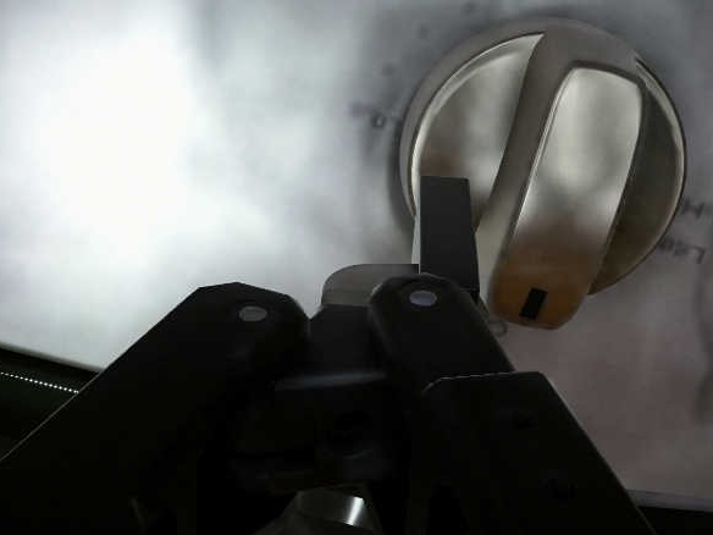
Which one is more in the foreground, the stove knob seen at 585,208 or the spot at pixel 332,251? stove knob seen at 585,208
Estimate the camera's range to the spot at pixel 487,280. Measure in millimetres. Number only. 176
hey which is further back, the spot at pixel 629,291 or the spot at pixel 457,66 spot at pixel 629,291
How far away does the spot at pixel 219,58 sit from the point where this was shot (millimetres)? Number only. 199
